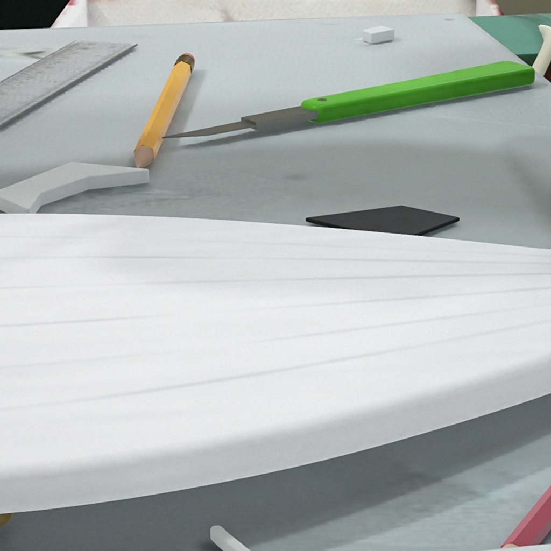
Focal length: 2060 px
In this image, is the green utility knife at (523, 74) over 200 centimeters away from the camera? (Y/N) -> N
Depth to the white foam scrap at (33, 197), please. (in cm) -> 70
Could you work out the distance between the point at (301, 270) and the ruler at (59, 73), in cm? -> 33
